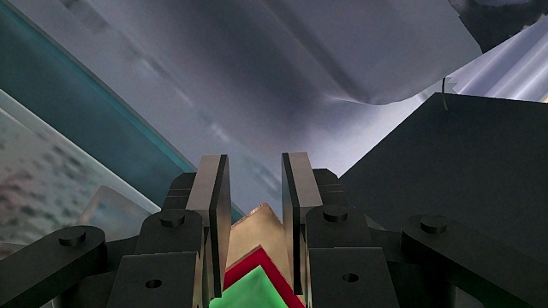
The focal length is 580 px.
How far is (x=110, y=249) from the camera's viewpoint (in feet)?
0.383

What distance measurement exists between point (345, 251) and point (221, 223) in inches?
1.83

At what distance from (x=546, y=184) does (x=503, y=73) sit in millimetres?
285

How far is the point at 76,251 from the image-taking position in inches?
4.17

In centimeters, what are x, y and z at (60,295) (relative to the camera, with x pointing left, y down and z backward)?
(4.0, 2.6, -10.8)

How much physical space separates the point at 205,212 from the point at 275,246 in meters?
0.043

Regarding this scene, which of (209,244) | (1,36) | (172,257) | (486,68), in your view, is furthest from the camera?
(486,68)

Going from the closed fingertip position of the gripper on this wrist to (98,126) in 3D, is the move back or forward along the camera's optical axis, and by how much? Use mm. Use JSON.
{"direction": "forward", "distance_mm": 32}

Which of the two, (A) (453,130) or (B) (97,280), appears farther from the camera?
(A) (453,130)

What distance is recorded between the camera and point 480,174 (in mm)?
388

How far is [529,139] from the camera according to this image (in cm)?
38.1

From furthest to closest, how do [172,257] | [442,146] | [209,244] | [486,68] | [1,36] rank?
[486,68], [442,146], [1,36], [209,244], [172,257]

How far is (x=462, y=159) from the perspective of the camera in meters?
0.421

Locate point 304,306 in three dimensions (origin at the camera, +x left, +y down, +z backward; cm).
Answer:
(-0.9, 4.3, -16.3)

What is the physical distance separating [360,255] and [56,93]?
0.419ft

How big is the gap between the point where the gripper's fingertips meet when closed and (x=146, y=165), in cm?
5.3

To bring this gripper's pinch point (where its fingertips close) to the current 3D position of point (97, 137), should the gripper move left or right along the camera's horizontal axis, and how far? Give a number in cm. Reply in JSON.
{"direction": "left", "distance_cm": 5.2}

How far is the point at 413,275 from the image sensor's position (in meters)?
0.110

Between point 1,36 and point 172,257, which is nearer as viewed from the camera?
point 172,257

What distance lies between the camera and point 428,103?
0.555 meters

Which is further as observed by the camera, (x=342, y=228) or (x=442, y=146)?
(x=442, y=146)

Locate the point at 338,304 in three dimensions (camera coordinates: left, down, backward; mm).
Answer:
(-9, 21, -81)

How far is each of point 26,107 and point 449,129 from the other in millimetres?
367

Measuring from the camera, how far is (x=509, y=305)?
9.2cm

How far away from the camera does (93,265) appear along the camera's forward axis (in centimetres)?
10.8

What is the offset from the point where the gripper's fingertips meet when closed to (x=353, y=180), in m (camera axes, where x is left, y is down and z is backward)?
(-0.077, 0.013, -0.374)
